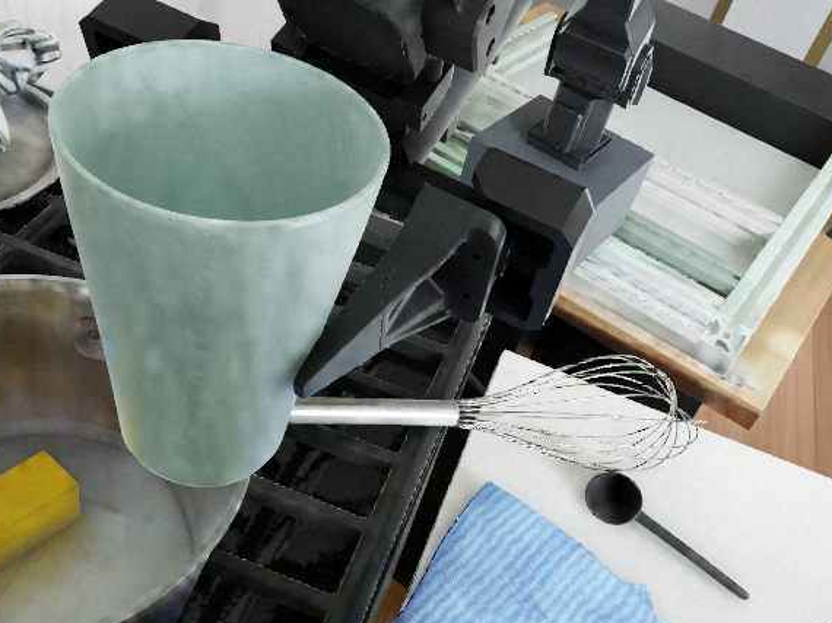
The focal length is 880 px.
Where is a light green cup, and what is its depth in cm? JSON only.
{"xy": [266, 143], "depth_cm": 28.3}
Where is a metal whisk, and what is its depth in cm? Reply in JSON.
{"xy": [431, 407], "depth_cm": 51.8}
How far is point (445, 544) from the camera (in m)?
0.506
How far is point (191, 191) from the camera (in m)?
0.291
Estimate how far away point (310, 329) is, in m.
0.257
